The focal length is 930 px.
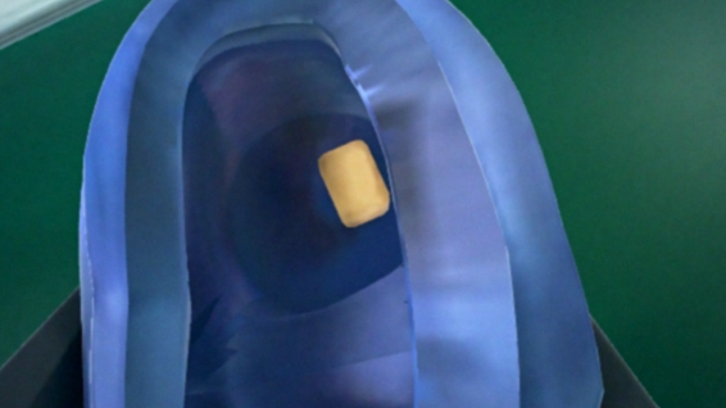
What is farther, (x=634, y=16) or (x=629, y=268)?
(x=634, y=16)

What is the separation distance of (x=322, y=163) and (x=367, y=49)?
85 millimetres

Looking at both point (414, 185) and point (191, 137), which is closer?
point (414, 185)

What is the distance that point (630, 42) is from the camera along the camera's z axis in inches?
18.13

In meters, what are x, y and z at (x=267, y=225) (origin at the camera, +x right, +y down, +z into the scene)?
(-0.020, 0.004, 0.196)

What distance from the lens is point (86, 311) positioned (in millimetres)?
108

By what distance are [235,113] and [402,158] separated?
0.224 feet

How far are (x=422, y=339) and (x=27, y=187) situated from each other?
398 mm

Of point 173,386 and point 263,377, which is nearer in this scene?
point 173,386

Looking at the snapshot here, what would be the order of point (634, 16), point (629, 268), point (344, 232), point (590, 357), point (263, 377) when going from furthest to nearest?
point (634, 16), point (629, 268), point (344, 232), point (263, 377), point (590, 357)

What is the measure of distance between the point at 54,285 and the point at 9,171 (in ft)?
0.22

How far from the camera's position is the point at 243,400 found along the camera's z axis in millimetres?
142

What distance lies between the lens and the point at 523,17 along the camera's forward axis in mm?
471

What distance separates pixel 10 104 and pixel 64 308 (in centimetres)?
39.2

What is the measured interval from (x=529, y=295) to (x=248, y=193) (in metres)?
0.11

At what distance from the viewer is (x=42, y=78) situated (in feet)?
1.57

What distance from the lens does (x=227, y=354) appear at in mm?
151

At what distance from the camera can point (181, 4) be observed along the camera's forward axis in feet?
0.36

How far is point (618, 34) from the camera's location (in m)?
0.46

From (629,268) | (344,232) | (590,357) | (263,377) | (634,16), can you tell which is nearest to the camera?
(590,357)

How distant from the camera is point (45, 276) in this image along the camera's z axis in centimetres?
43.7

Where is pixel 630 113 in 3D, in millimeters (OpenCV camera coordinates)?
(129, -44, 446)

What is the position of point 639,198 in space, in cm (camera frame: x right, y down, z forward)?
(12.8, -0.3, 42.9)
